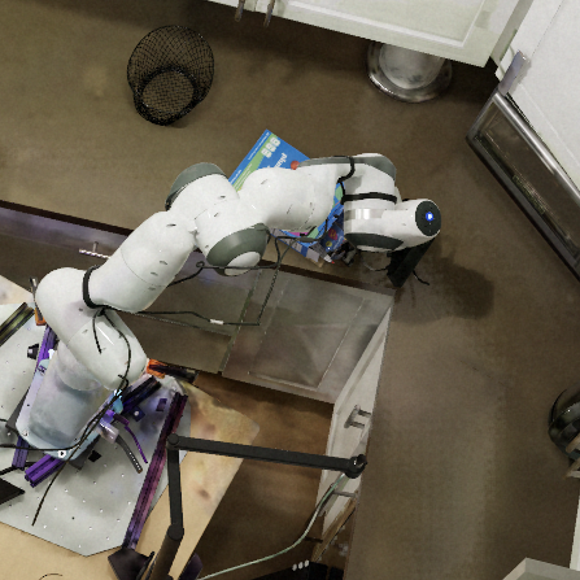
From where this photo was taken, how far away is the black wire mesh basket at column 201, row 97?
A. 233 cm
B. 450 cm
B
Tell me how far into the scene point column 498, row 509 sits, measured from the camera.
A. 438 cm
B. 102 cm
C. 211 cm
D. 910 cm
A
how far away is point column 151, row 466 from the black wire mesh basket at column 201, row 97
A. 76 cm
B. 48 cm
A
